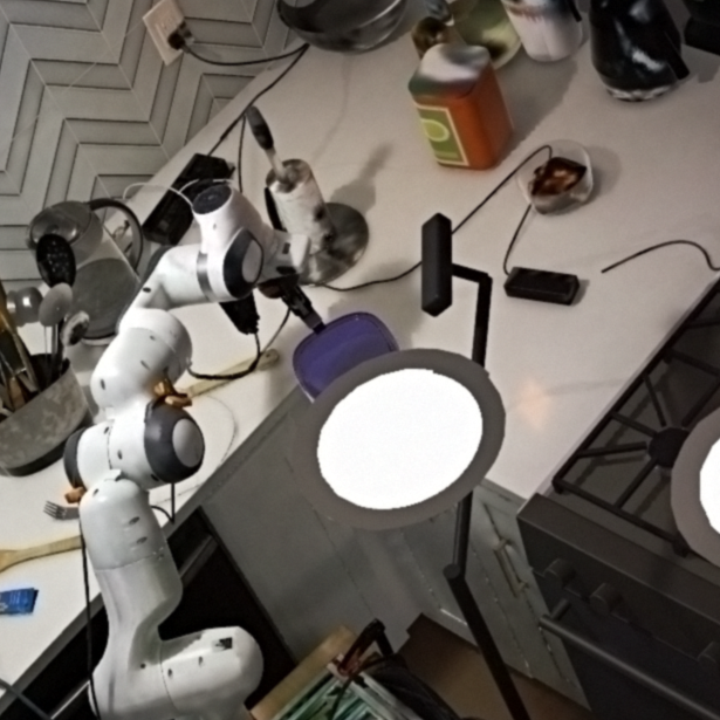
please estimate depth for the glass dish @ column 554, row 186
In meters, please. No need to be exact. 3.4
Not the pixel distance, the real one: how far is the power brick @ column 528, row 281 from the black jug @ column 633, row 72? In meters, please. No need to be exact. 0.5
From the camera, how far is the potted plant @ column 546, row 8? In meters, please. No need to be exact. 3.6
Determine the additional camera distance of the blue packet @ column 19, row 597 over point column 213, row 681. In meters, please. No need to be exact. 0.5
